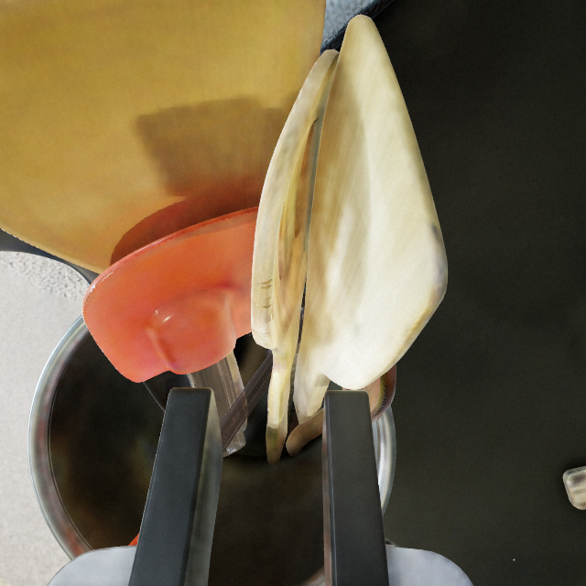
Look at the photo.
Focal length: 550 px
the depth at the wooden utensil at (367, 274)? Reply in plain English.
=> Close to 11.5cm.
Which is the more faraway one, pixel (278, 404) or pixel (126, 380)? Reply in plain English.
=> Pixel (126, 380) is the more distant one.
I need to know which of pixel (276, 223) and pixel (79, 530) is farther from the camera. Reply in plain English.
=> Probably pixel (79, 530).
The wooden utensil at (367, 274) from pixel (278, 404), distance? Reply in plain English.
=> About 15.1cm, straight-line.
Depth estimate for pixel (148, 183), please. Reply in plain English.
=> About 14.5cm from the camera.
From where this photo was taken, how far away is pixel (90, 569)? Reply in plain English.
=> Roughly 7.3cm from the viewpoint.
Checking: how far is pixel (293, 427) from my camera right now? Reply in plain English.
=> About 37.1cm from the camera.
